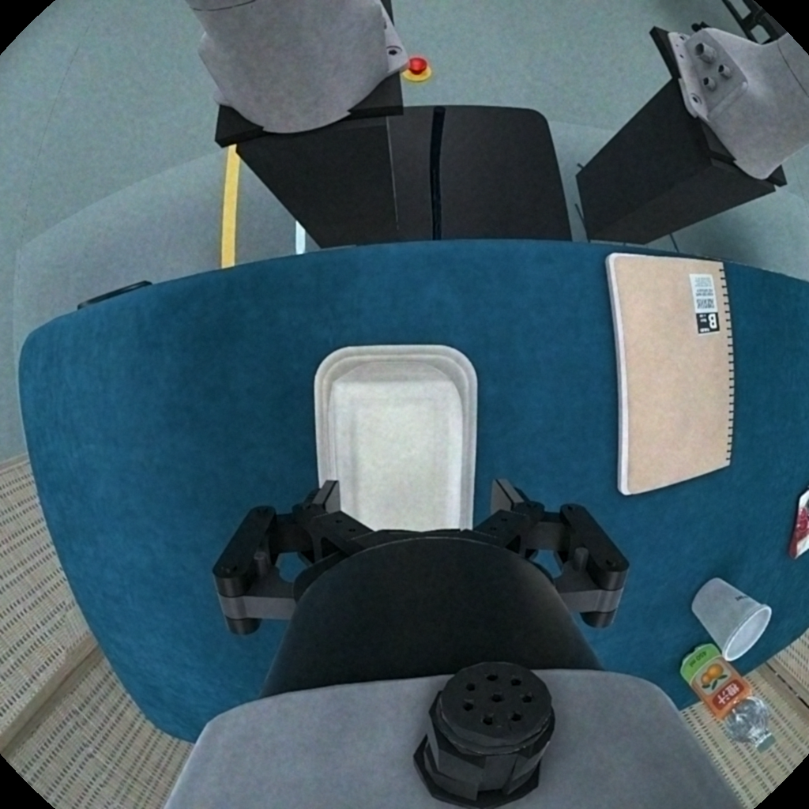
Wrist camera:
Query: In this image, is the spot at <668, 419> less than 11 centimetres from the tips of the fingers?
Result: Nope.
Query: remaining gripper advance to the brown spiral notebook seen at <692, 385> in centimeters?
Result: 7.2 centimetres.
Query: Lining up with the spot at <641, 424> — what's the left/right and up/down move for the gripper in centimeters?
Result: Right 19.9 centimetres, then up 2.4 centimetres.
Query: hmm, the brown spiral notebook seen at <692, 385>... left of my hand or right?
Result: Right.
